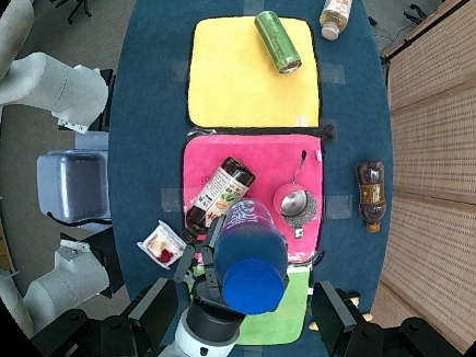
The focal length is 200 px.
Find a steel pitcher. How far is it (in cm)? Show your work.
Location: (297, 203)
Edge pixels: (273, 200), (310, 192)
Span in pixels = √((310 - 273)² + (200 - 192)²) = 38 px
Physical span ≈ 7.5 cm
Depth = focal length × physical span / span in pixels = 200 × 7.5 / 38 = 39.5 cm
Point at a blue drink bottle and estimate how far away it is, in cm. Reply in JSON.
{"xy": [244, 235], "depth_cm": 14.3}
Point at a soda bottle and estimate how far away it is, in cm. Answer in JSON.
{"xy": [371, 185], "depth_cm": 34.8}
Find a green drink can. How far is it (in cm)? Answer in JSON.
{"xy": [270, 30], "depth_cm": 35.2}
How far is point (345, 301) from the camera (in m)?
0.067
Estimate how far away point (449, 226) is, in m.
0.466
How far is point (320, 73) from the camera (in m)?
0.408
